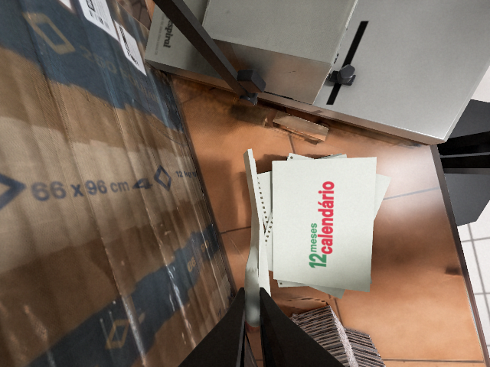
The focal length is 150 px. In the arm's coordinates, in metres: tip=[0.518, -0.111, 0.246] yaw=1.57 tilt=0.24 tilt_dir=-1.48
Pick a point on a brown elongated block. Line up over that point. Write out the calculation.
Brown elongated block: pixel (311, 130)
Spot straight below the gripper: (270, 218)
Gap right in the image ≈ 0.064 m
Gap up in the image ≈ 0.145 m
Image right, in the arm's axes = (cos(yaw), sin(yaw)) = (cos(1.57), sin(1.57)) = (0.001, 1.000)
Image up, in the arm's axes = (-sin(yaw), cos(yaw)) = (-1.000, 0.001)
Move = gap right × image right + gap up × image up = 0.064 × (0.001, 1.000) + 0.145 × (-1.000, 0.001) = (-0.145, 0.064) m
Goal = tip + move = (0.518, -0.111) + (-0.145, 0.064) = (0.373, -0.047) m
Distance to move = √((-0.145)² + 0.064²) = 0.158 m
Lined up before moving (within 0.02 m)? 0.158 ≥ 0.02, so no
